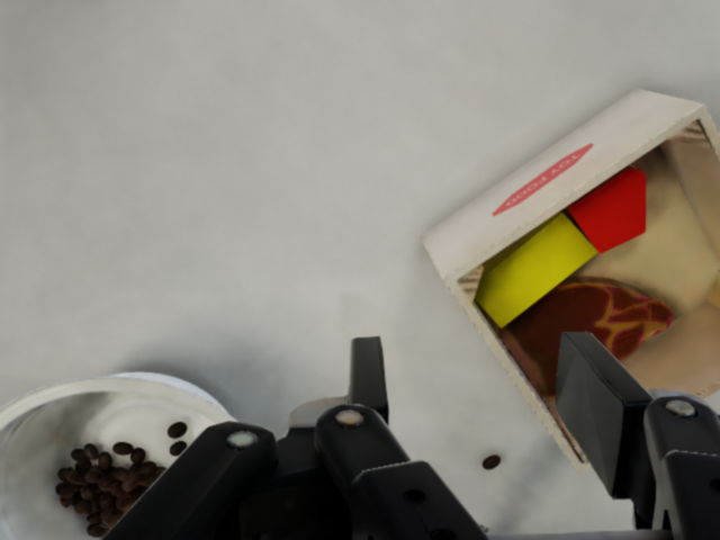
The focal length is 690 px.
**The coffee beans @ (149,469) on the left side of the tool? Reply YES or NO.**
YES

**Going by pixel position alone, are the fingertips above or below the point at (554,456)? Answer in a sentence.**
The fingertips appear above the point at (554,456) in the frame.

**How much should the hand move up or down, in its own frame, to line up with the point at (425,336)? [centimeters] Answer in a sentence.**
The up/down offset of the point at (425,336) from the tool axis, in the gripper frame, is 7.6 cm down.

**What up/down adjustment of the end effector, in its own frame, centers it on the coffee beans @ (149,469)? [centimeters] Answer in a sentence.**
The up/down move of the end effector in its own frame that lines it up with the coffee beans @ (149,469) is 14.9 cm down.

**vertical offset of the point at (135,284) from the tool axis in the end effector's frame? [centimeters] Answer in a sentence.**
In the gripper's frame, the vertical correction needed to align with the point at (135,284) is 4.0 cm down.

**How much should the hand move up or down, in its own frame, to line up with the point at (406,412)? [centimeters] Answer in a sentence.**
The up/down move of the end effector in its own frame that lines it up with the point at (406,412) is 12.4 cm down.

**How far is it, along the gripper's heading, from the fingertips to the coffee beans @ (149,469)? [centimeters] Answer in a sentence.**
In the pointing direction, the distance still to close between the jaws and the coffee beans @ (149,469) is 18.7 cm.

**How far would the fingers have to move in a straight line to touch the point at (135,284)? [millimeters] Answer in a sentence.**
The gap between the jaw tips and the point at (135,284) is about 239 mm.

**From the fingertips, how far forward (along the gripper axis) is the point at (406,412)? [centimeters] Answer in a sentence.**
Depth-wise, along the approach, the point at (406,412) lies in front of the fingers by 20.3 cm.

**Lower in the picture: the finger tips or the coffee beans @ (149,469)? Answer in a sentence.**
In the picture, the coffee beans @ (149,469) appears lower than the finger tips.

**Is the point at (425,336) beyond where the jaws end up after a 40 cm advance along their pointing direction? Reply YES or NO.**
NO

